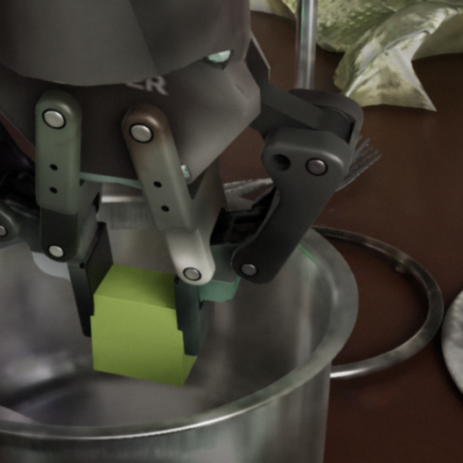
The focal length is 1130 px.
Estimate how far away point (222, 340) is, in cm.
43.6
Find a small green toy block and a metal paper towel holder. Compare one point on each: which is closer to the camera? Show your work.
Small green toy block: at (150, 341), depth ≈ 37.6 cm
Metal paper towel holder: at (427, 333), depth ≈ 47.4 cm
Compare the depths: 37.6 < 47.4
Closer: small green toy block
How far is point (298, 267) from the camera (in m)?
0.392
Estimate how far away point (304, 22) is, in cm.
42.7
